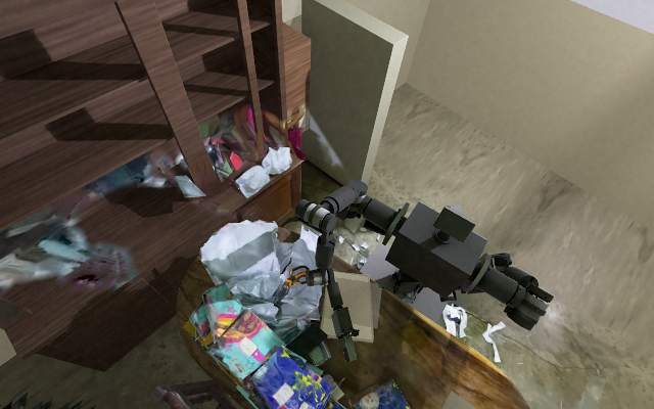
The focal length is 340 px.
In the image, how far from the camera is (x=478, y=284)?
4.025 ft

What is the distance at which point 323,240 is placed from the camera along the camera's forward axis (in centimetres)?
116.4

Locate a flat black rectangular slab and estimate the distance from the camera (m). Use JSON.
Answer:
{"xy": [307, 339], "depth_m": 1.399}

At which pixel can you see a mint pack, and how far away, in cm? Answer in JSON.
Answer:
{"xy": [247, 338], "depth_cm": 115.3}

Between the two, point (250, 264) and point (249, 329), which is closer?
point (249, 329)

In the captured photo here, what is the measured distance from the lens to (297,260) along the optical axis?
4.992 ft

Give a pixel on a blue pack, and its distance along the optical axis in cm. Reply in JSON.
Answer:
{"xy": [274, 377], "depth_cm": 108.6}

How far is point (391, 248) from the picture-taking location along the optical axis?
134.0cm

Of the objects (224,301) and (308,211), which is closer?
(308,211)

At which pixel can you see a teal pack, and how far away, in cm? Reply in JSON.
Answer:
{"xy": [224, 299], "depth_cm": 123.1}

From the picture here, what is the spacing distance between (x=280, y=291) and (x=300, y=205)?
0.46 meters

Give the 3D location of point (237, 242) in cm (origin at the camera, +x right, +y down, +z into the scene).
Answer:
(-36.4, 15.6, 136.2)

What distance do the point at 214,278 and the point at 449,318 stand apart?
1677 mm

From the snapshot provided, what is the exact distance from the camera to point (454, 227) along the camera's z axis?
1.04 metres

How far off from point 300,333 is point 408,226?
2.105ft

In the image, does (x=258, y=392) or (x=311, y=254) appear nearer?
(x=258, y=392)

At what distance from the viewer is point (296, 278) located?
1.47 m

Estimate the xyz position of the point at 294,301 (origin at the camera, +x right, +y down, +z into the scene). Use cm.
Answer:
(-13.5, 40.4, 140.0)

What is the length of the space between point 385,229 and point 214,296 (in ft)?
2.30

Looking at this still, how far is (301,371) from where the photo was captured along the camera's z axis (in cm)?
109.9

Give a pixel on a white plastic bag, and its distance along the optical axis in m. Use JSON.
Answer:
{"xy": [227, 260], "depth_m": 1.334}

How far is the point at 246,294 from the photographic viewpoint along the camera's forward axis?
51.99 inches
